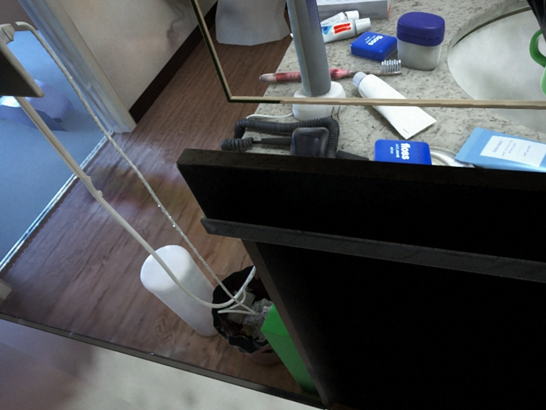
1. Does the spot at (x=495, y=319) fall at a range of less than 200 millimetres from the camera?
No
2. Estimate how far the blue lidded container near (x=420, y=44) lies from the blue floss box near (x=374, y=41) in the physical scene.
78 millimetres
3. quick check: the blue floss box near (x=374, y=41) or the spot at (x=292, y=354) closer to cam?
The blue floss box near (x=374, y=41)
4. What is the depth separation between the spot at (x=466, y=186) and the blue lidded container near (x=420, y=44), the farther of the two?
192 millimetres
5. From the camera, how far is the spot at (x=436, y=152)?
375 millimetres
